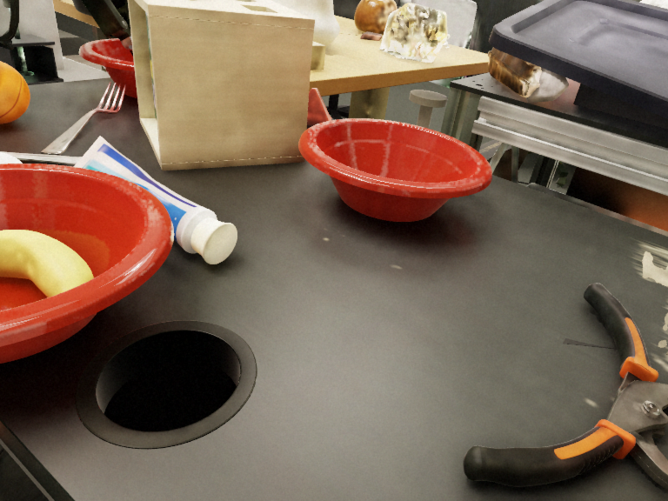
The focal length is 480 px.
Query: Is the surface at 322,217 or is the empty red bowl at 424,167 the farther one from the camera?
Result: empty red bowl at 424,167
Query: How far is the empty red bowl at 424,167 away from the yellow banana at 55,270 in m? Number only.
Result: 0.34
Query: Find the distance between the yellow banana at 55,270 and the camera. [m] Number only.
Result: 0.28
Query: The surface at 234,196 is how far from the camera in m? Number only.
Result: 0.44
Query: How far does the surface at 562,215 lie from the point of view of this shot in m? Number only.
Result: 0.48
